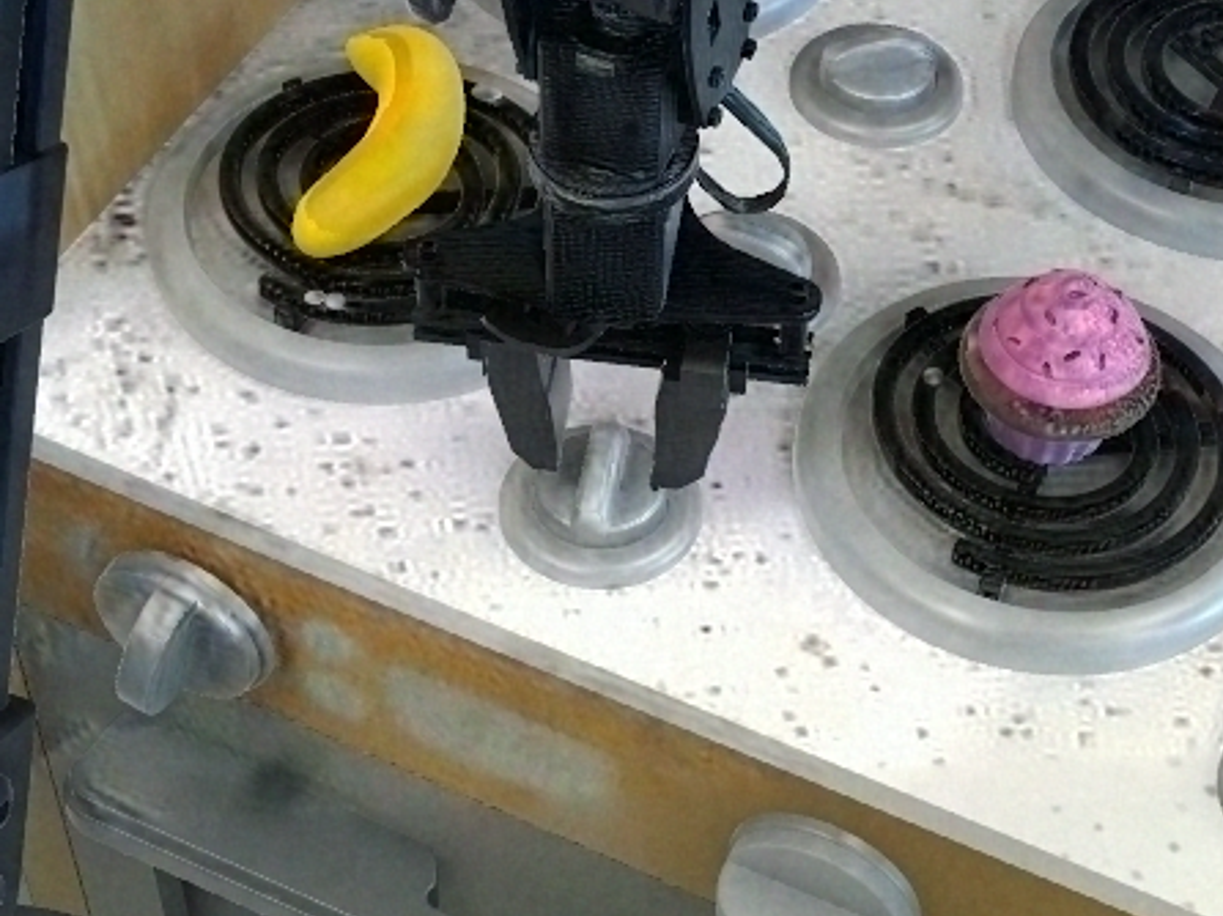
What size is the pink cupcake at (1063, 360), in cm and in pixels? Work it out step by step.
True size ≈ 4.6 cm
Edge pixels: (984, 408), (1140, 315)
Apparent size = √((1140 - 984)² + (408 - 315)²) = 182 px
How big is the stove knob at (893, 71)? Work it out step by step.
True size ≈ 3.6 cm
Edge pixels: (820, 63), (934, 76)
Apparent size = √((934 - 820)² + (76 - 63)²) = 115 px
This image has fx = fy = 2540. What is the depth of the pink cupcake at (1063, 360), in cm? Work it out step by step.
Depth = focal length · true size / apparent size = 2540 · 4.6 / 182 = 64.2 cm
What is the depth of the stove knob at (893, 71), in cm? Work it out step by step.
Depth = focal length · true size / apparent size = 2540 · 3.6 / 115 = 79.5 cm
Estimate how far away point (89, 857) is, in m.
0.879
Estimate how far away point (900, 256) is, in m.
0.745
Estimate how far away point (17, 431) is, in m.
0.307
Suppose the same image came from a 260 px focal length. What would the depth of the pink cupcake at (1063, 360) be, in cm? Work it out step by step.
Depth = focal length · true size / apparent size = 260 · 4.6 / 182 = 6.6 cm
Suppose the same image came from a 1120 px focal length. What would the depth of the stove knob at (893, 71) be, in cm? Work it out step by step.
Depth = focal length · true size / apparent size = 1120 · 3.6 / 115 = 35.1 cm
